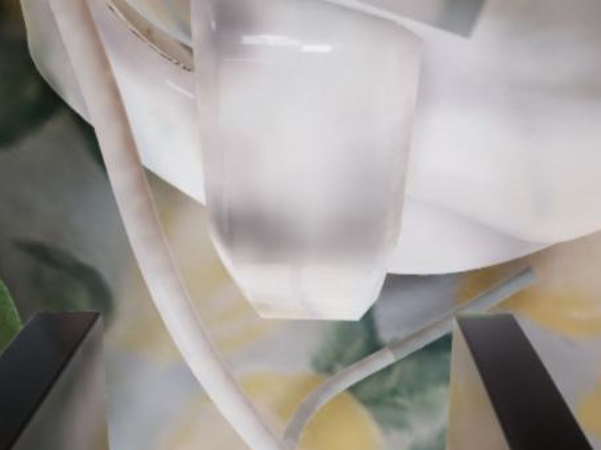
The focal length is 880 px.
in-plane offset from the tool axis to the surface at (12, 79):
0.095m to the left / 0.012m up
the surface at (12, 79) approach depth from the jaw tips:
0.193m
